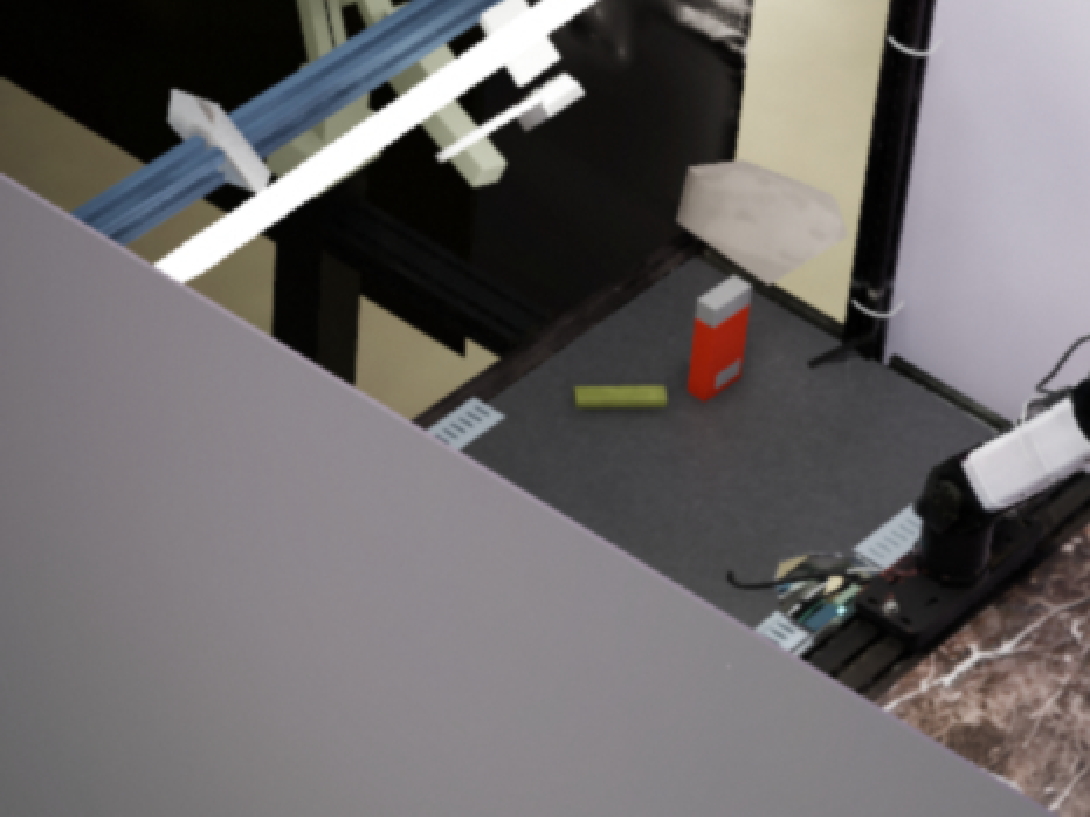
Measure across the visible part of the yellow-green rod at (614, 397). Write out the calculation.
Physical span ≈ 8.5 cm
Edge pixels: (573, 397), (666, 397)
Span in the image = 666 - 573 = 93 px
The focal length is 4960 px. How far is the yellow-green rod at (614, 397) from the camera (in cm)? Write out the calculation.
Distance = focal length * physical span / span in the image = 4960 * 8.5 / 93 = 453.3 cm
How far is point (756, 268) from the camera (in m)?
4.679
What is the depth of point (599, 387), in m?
4.536
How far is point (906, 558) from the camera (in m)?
4.377
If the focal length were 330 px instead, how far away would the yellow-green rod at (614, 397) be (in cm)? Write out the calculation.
Distance = focal length * physical span / span in the image = 330 * 8.5 / 93 = 30.2 cm
